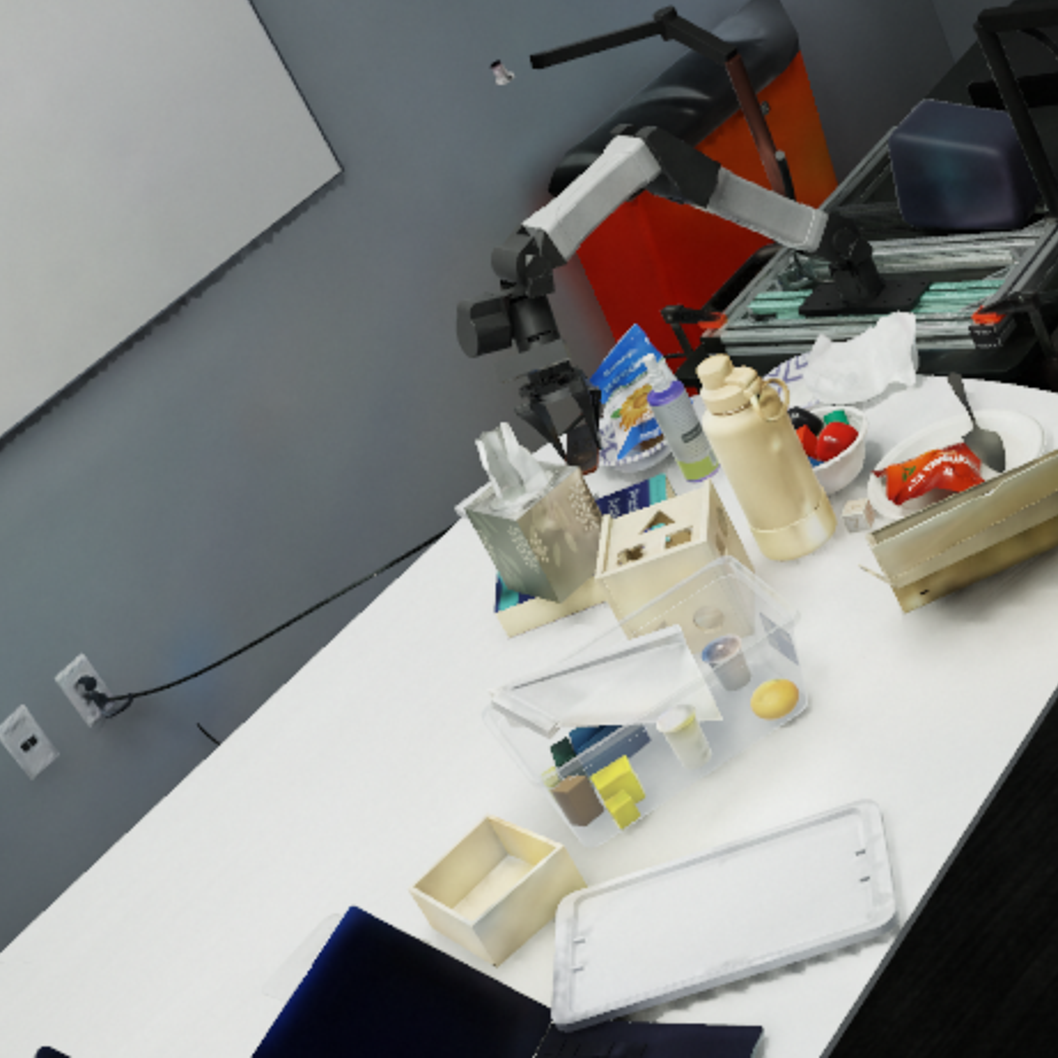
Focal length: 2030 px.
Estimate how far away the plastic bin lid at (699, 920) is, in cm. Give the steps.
True size ~ 34.4 cm
Edges: (553, 966), (890, 861)
Size in the image = sqrt((890 - 553)**2 + (966 - 861)**2) = 353 px
Distance from the camera = focal length * true size / size in the image = 2030 * 34.4 / 353 = 197.8 cm
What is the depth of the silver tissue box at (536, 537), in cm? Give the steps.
True size ~ 15.2 cm
Edges: (493, 562), (596, 505)
Size in the image = sqrt((596 - 493)**2 + (562 - 505)**2) = 118 px
Distance from the camera = focal length * true size / size in the image = 2030 * 15.2 / 118 = 261.5 cm
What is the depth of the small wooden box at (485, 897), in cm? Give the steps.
True size ~ 14.9 cm
Edges: (444, 936), (548, 839)
Size in the image = sqrt((548 - 444)**2 + (936 - 839)**2) = 142 px
Distance from the camera = focal length * true size / size in the image = 2030 * 14.9 / 142 = 213.0 cm
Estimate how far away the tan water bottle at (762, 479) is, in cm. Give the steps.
True size ~ 9.5 cm
Edges: (734, 493), (807, 459)
Size in the image = sqrt((807 - 734)**2 + (493 - 459)**2) = 81 px
Distance from the camera = focal length * true size / size in the image = 2030 * 9.5 / 81 = 238.1 cm
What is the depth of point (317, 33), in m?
3.983
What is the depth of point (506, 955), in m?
2.034
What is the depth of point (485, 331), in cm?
250.9
